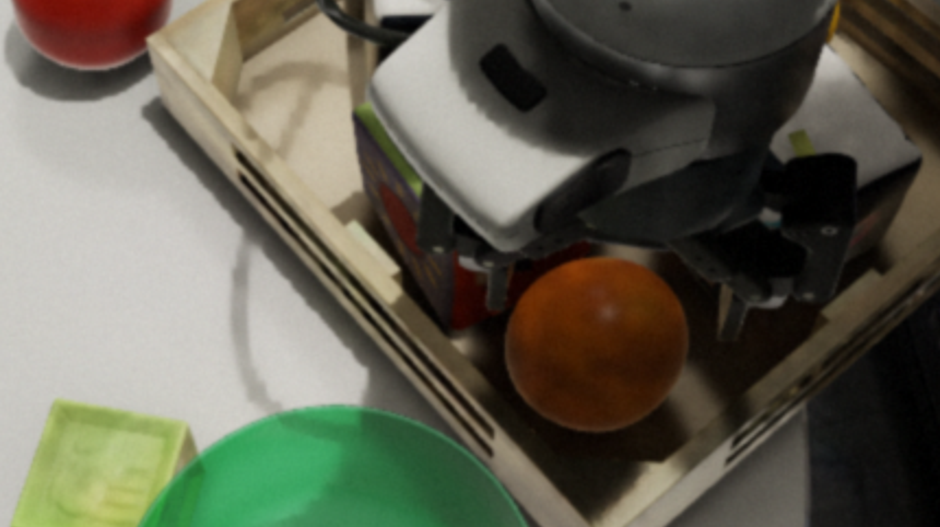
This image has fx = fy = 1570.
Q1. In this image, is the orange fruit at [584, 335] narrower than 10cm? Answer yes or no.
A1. yes

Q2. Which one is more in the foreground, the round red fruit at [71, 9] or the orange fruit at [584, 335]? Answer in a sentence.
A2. The orange fruit is nearer.

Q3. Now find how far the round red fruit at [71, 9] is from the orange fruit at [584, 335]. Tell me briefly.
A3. About 27.6cm apart.

